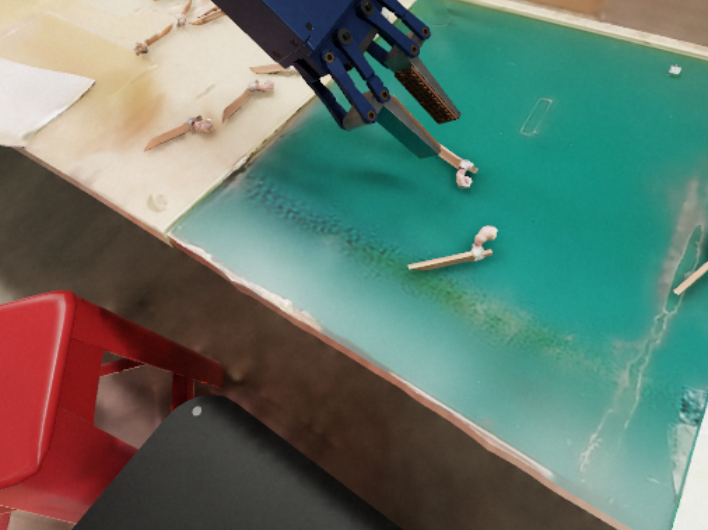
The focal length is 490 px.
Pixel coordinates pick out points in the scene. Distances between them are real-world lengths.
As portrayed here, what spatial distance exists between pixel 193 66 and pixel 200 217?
8.34 inches

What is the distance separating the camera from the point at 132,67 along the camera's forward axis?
529 mm

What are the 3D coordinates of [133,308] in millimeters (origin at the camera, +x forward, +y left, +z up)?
(1274, 525, -84)

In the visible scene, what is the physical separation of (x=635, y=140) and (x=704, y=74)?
11.3 cm

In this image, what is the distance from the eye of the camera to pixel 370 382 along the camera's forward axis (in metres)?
1.074

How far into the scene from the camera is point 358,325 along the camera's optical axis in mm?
332

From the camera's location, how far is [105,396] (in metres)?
1.169

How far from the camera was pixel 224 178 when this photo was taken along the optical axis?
16.56 inches

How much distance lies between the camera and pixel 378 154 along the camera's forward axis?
16.02 inches

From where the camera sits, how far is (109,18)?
593mm

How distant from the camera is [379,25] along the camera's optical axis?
29.6 cm

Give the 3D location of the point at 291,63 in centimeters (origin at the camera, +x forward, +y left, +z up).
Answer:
(29.0, 3.6, 12.8)

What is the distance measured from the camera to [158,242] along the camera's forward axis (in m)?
1.367

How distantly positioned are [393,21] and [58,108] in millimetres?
359

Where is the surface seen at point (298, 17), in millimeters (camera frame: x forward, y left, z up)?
(261, 30, 143)

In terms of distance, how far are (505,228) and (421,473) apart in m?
0.743

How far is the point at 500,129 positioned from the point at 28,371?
26.13 inches
